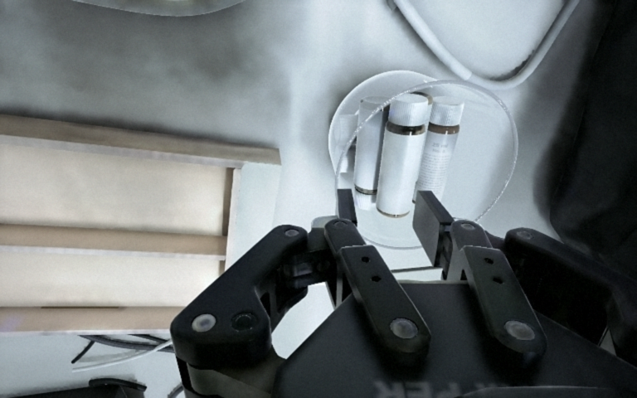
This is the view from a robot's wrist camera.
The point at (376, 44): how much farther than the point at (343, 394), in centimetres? 16.1 cm
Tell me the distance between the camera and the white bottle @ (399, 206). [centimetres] 21.8 cm
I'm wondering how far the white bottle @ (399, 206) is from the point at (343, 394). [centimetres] 16.2 cm
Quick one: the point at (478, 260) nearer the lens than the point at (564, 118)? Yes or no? Yes
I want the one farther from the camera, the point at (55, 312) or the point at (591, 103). The point at (55, 312)
